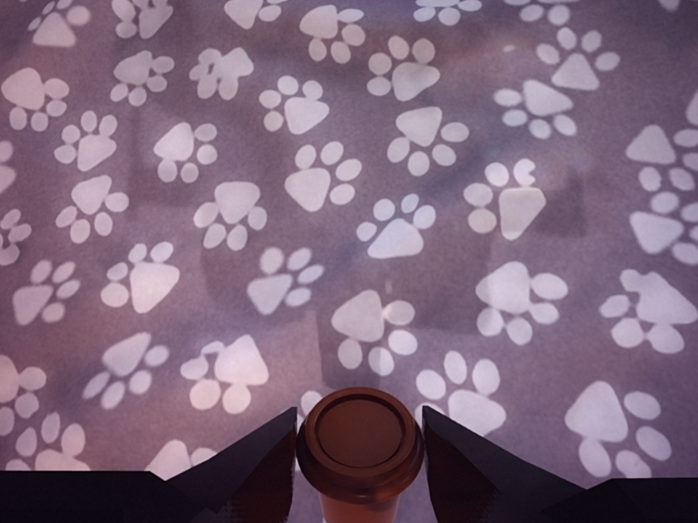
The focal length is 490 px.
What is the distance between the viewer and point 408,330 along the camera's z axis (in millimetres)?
180

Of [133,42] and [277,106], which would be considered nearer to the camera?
[277,106]

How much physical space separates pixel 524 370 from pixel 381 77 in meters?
0.136

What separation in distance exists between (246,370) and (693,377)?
0.151 metres

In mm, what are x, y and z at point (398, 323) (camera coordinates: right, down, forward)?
(18, 23, 180)

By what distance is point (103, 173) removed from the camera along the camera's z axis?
222 millimetres

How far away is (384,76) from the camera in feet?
0.710

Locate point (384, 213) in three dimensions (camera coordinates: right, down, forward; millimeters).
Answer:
(14, -19, 194)

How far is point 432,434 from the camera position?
106 millimetres

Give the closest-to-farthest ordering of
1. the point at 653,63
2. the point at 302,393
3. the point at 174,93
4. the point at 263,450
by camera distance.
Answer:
the point at 263,450
the point at 302,393
the point at 653,63
the point at 174,93

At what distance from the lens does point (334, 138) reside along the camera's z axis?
0.208 meters

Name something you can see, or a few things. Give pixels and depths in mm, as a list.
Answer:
- small reddish-brown cylinder (356,475): 103 mm

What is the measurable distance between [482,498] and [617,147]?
0.539ft

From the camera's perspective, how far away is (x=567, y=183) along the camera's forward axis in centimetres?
18.7

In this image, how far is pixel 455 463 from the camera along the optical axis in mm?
92

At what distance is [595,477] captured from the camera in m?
0.157

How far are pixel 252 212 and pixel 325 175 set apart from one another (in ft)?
0.113

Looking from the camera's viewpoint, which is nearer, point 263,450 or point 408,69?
point 263,450
